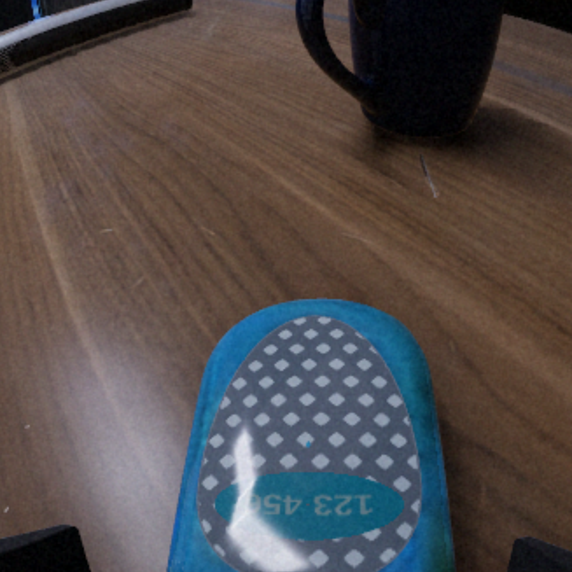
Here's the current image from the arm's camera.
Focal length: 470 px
Query: Please tell me the depth of the turquoise case at (317, 569) as seen from the camera.
Result: 67mm
Query: Please tell me the depth of the long white roll at (9, 60) as seen from the camera.
Result: 393mm
Query: Tell me how far into the scene point (301, 60) sits, measured from the camera.
Result: 344mm
